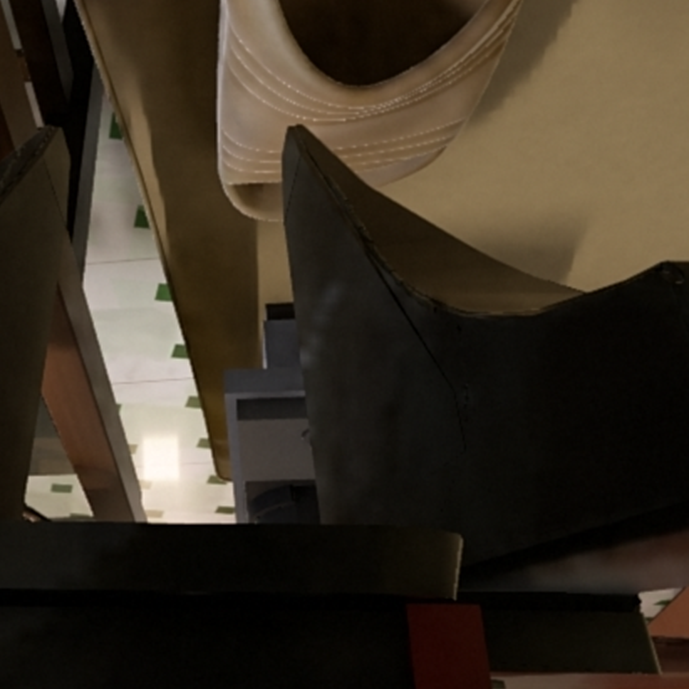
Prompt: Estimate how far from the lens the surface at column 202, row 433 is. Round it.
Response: 139 cm

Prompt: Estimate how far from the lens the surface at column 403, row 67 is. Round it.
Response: 32 cm

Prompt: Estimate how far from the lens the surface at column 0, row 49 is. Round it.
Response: 23 cm

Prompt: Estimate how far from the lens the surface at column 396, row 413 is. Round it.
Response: 8 cm

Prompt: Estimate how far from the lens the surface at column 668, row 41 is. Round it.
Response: 37 cm

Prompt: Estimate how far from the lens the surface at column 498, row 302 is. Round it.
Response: 7 cm

